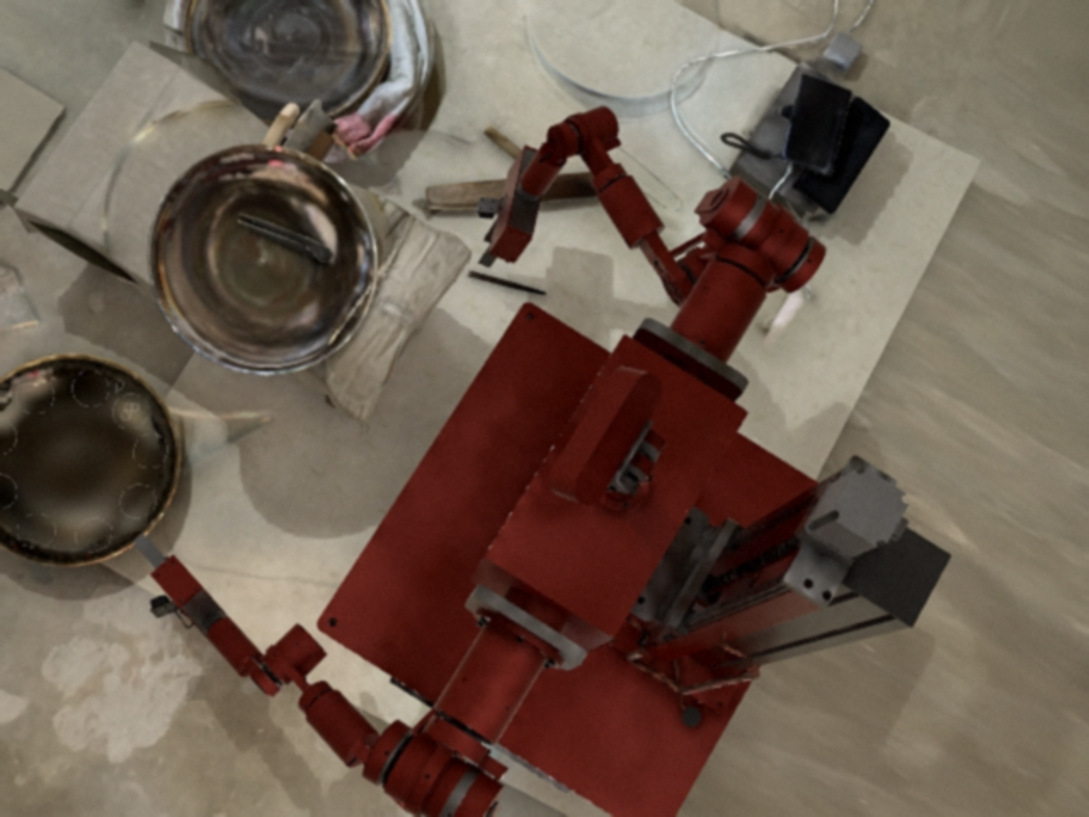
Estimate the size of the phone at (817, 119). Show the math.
Real size ≈ 14.9 cm
Edges: (805, 168), (827, 81)
Size in the image = √((827 - 805)² + (168 - 81)²) = 90 px
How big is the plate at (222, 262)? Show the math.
Real size ≈ 32.3 cm
Edges: (262, 145), (262, 374)
Size in the image = 374 - 145 = 229 px
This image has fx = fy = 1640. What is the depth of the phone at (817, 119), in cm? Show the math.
Depth = focal length · real size / size in the image = 1640 · 14.9 / 90 = 271.5 cm
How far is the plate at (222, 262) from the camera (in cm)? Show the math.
Depth = focal length · real size / size in the image = 1640 · 32.3 / 229 = 231.3 cm
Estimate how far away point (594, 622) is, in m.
1.795
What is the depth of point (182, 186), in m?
2.270
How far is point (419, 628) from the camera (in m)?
2.285
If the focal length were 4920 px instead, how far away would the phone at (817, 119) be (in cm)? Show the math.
Depth = focal length · real size / size in the image = 4920 · 14.9 / 90 = 814.5 cm
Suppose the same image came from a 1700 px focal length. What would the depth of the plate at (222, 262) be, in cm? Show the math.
Depth = focal length · real size / size in the image = 1700 · 32.3 / 229 = 239.8 cm
